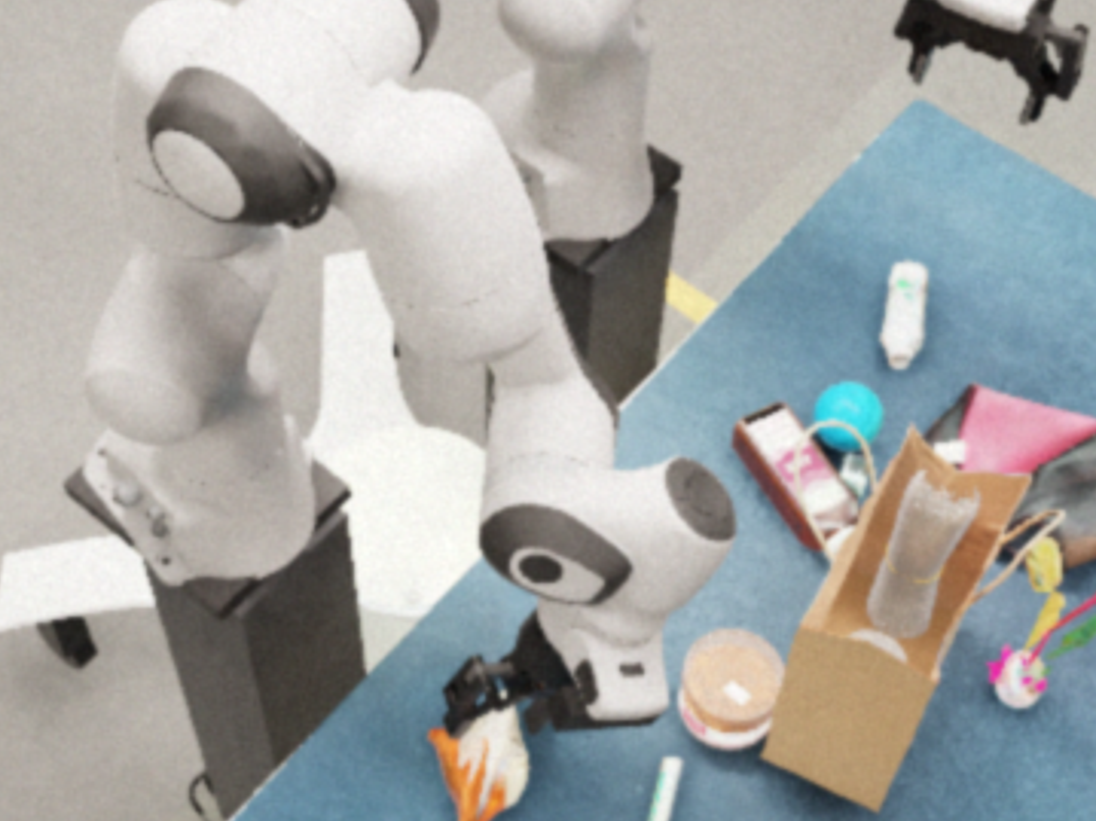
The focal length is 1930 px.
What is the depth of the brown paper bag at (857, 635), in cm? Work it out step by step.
True size ~ 29.7 cm
Edges: (792, 772), (942, 457)
Size in the image = sqrt((942 - 792)**2 + (772 - 457)**2) = 349 px
Depth = focal length * true size / size in the image = 1930 * 29.7 / 349 = 164.2 cm
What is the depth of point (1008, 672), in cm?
162.8
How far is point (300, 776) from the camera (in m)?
1.633
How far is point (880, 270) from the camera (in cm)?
191.6
